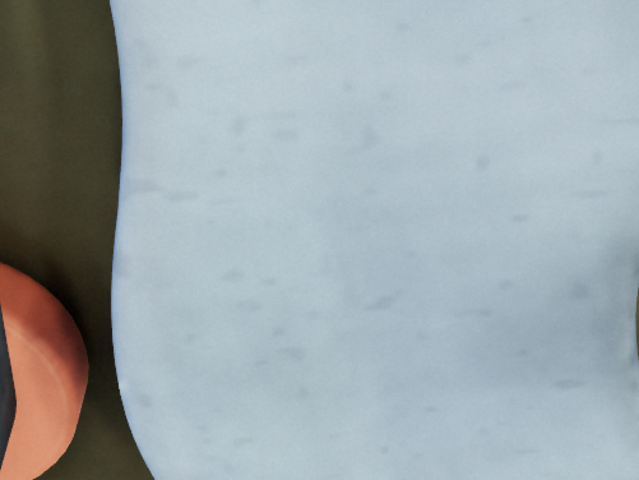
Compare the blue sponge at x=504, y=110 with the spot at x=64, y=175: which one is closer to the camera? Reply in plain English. It's the blue sponge at x=504, y=110.
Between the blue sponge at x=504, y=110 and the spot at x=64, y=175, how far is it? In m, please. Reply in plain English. That's roughly 0.062m.
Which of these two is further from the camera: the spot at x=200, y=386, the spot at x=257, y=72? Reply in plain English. The spot at x=200, y=386 is the farther one.
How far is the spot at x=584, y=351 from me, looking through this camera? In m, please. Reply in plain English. The spot at x=584, y=351 sits about 0.170m away.
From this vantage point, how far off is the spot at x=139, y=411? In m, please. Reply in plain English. I'd say 0.177m.
